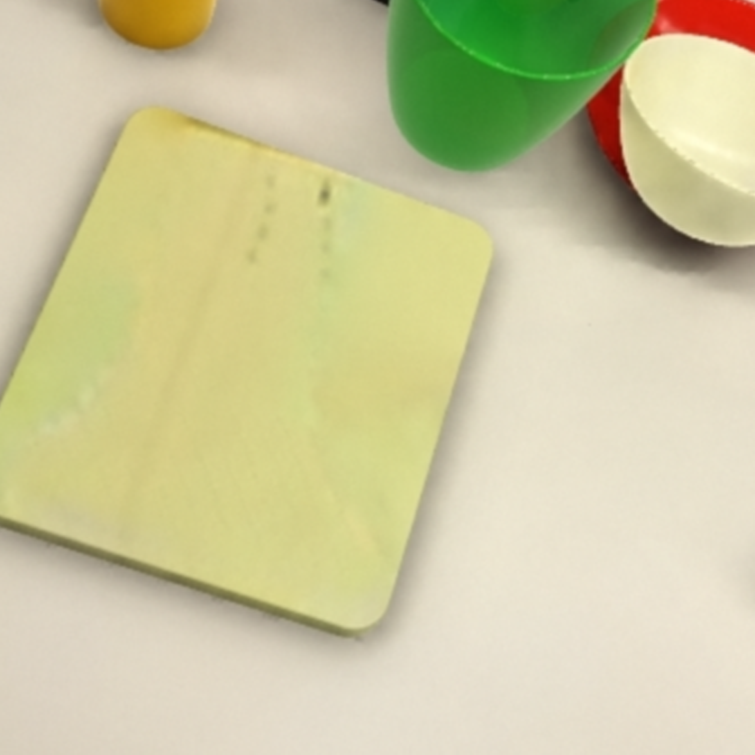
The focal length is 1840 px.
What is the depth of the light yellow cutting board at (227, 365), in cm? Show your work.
Physical span ~ 11.5 cm
Edge pixels: (42, 304), (437, 435)
Span in pixels = sqrt((437 - 42)**2 + (435 - 304)**2) = 416 px
Depth = focal length * physical span / span in pixels = 1840 * 11.5 / 416 = 50.9 cm
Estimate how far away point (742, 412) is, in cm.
57.1
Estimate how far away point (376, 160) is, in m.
0.571
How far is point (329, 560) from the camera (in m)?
0.497
